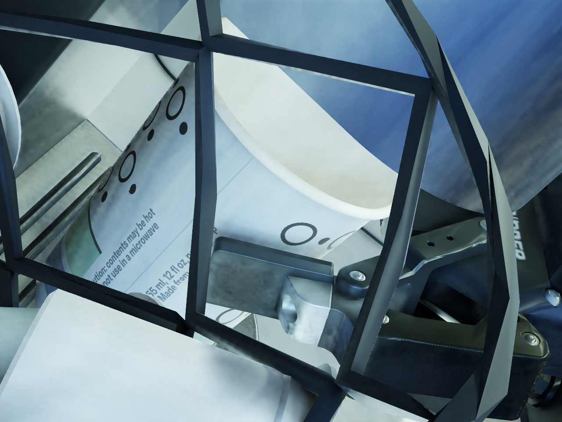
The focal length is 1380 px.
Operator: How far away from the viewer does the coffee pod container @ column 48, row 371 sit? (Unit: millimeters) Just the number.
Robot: 190
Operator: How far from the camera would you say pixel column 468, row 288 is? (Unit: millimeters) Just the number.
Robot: 437
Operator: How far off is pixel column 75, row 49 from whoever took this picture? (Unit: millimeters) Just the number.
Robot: 368
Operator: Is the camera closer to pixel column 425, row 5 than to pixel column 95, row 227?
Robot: yep
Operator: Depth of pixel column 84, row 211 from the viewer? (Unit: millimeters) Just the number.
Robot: 473
